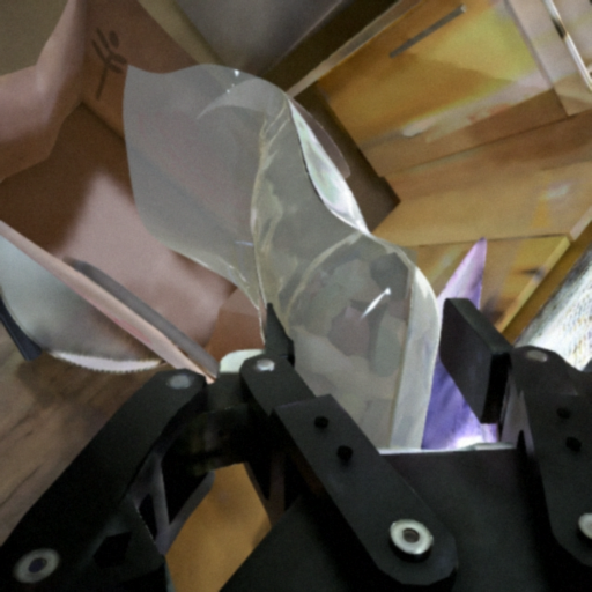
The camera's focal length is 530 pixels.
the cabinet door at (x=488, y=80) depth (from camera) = 95.7 centimeters
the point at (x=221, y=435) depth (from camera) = 11.2 centimeters
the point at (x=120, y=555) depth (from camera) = 7.6 centimeters
